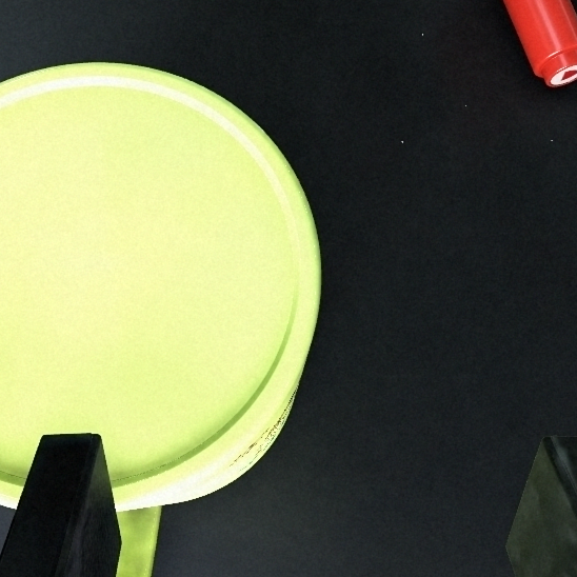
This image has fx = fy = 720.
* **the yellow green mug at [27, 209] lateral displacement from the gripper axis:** left by 50 millimetres
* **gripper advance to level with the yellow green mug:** 53 millimetres
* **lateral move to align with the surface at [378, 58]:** right by 32 millimetres
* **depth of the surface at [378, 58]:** 247 millimetres
